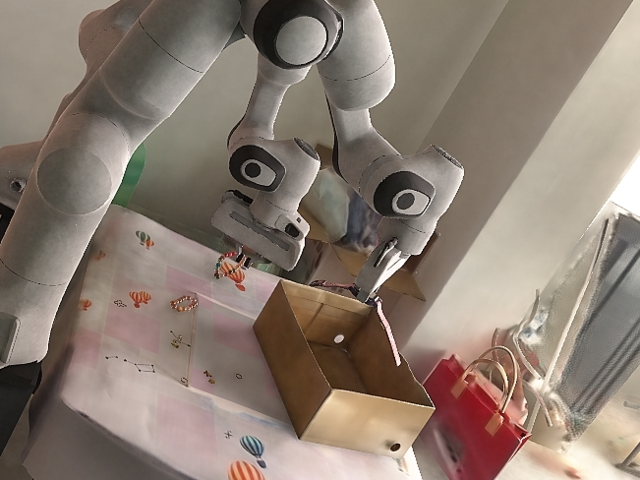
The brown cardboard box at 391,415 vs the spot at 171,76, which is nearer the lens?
the spot at 171,76

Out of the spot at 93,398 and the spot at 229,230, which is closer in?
the spot at 93,398

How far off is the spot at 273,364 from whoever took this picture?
1.69 metres

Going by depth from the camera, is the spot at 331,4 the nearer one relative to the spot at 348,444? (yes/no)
yes

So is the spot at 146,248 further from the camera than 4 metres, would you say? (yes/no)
no

